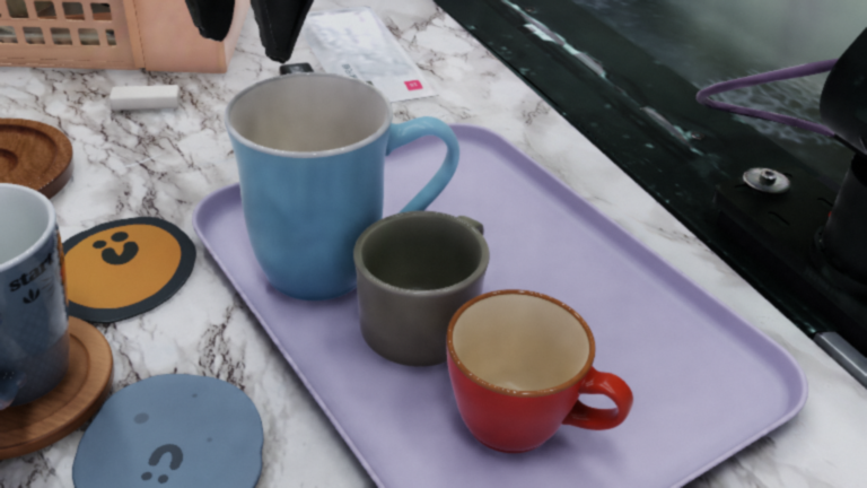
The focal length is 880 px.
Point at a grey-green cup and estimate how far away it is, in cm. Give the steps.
Location: (443, 252)
Endpoints: (421, 210), (421, 367)
Size in the image = 367 - 210 = 157 px
Physical size: about 8.2 cm
Depth = focal length * physical size / size in the image = 880 * 8.2 / 157 = 46.0 cm
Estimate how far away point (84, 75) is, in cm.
68.0
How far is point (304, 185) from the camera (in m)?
0.420
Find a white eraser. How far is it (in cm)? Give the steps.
Location: (119, 98)
Endpoints: (109, 98), (180, 96)
Size in the image = sqrt((180 - 109)^2 + (98 - 96)^2) = 71 px
Physical size: about 4.9 cm
Depth = focal length * physical size / size in the image = 880 * 4.9 / 71 = 60.7 cm
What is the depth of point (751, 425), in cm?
42.5
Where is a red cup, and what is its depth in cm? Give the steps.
Location: (534, 385)
Endpoints: (514, 289), (554, 433)
Size in the image = sqrt((554 - 514)^2 + (433 - 289)^2) = 149 px
Physical size: about 6.8 cm
Depth = focal length * physical size / size in the image = 880 * 6.8 / 149 = 40.2 cm
